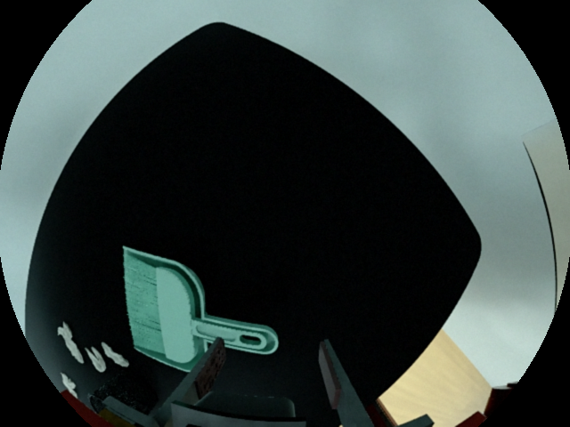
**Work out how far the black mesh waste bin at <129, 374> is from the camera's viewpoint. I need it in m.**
0.17 m

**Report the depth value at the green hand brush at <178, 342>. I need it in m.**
0.17 m

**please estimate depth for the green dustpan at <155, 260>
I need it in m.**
0.20 m

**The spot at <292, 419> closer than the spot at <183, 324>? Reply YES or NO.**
YES

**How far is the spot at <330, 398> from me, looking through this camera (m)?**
0.07 m

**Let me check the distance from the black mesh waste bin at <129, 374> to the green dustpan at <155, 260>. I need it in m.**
0.22 m

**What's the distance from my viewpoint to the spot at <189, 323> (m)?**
0.17 m

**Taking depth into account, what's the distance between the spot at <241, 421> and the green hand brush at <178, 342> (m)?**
0.22 m

